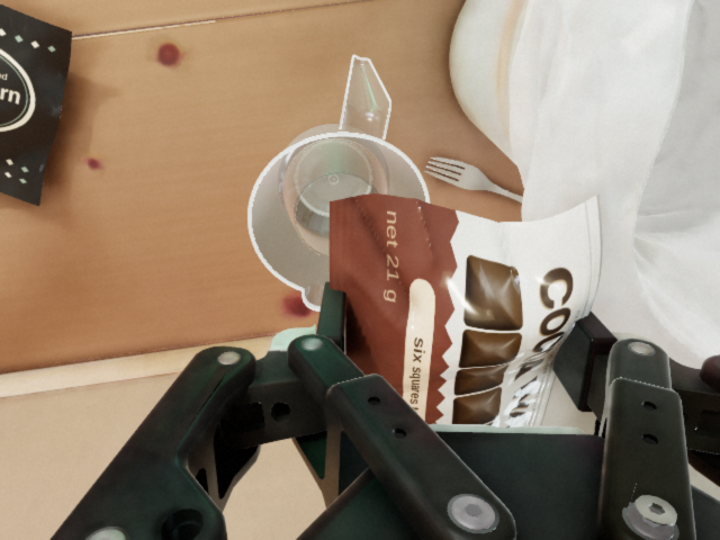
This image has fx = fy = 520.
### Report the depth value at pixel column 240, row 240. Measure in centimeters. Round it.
About 52 cm

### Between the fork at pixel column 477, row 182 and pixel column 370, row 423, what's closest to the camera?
Pixel column 370, row 423

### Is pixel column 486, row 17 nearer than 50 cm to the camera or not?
Yes

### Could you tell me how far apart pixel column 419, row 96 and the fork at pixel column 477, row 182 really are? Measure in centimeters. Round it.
About 10 cm

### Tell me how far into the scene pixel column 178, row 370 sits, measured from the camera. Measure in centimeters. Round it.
About 52 cm

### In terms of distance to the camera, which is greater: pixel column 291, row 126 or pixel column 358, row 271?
Pixel column 291, row 126

